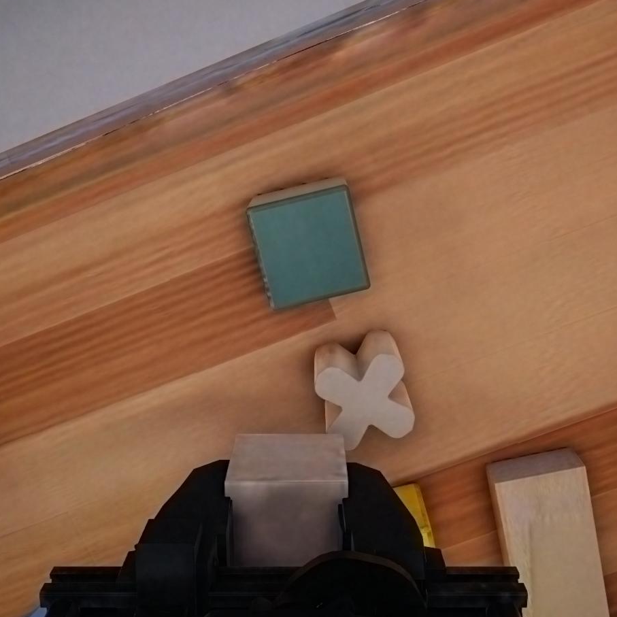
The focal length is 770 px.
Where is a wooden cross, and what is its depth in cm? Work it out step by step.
Pixel: (378, 391)
Edge pixels: (324, 399), (401, 380)
Size in pixels = √((401 − 324)² + (399 − 380)²) = 79 px
Real size ≈ 2.3 cm
Depth = focal length × real size ÷ size in pixels = 770 × 2.3 ÷ 79 = 22.4 cm
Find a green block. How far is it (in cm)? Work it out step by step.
Pixel: (320, 218)
Edge pixels: (293, 187), (321, 300)
Size in pixels = √((321 − 293)² + (300 − 187)²) = 116 px
Real size ≈ 3.4 cm
Depth = focal length × real size ÷ size in pixels = 770 × 3.4 ÷ 116 = 22.6 cm
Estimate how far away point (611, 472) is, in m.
0.259
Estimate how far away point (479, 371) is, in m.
0.250
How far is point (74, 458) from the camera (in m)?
0.257
